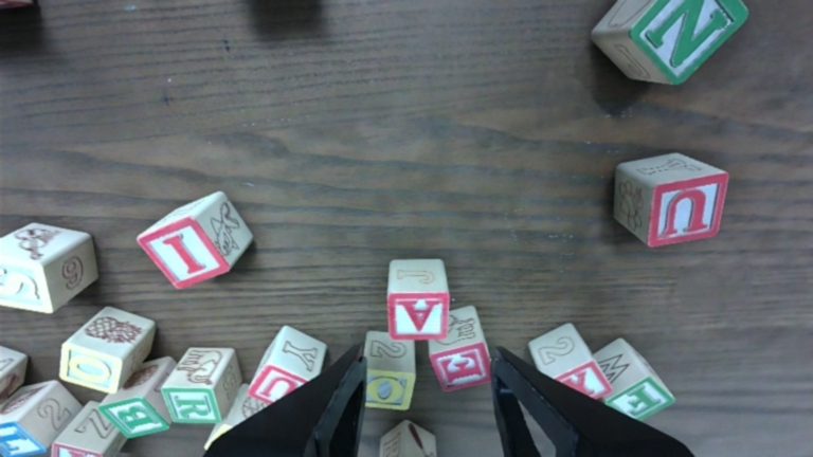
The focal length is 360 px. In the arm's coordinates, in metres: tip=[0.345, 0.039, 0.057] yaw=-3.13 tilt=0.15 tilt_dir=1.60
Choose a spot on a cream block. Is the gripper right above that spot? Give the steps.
Cream block: at (54, 277)
Going straight down, the gripper lands at: (424, 312)
Offset right in the picture ≈ -0.178 m
Offset up in the picture ≈ 0.018 m
Picture right, in the arm's axes = (cos(yaw), sin(yaw)) = (cos(-3.13), sin(-3.13)) = (-1.000, -0.012)
Picture up, in the arm's axes = (-sin(yaw), cos(yaw)) = (0.012, -1.000)
Move = offset right × picture right + offset up × picture up = -0.178 × (-1.000, -0.012) + 0.018 × (0.012, -1.000) = (0.178, -0.016) m
Goal = tip + move = (0.345, 0.039) + (0.178, -0.016) = (0.523, 0.023) m
Distance to move = √(0.178² + (-0.016)²) = 0.179 m
Lined up (within 0.02 m)? 0.179 ≥ 0.02, so no
